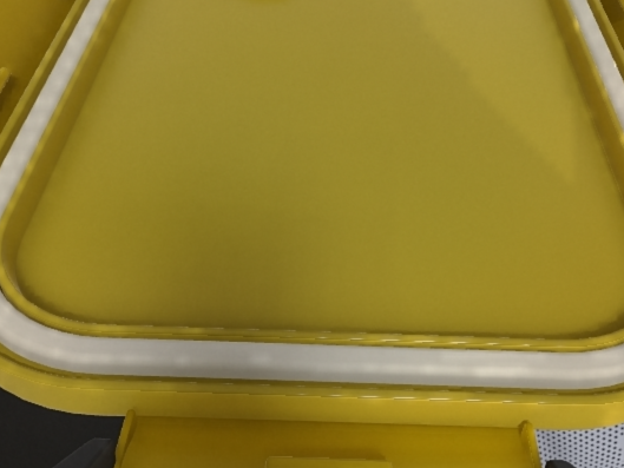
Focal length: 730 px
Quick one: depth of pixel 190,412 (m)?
0.116 m

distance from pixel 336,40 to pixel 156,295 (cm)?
9.3 cm

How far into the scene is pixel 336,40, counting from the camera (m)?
0.193 m

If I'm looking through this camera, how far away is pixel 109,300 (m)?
0.131 m

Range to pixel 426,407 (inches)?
4.4 in

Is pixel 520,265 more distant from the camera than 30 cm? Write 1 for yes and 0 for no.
0

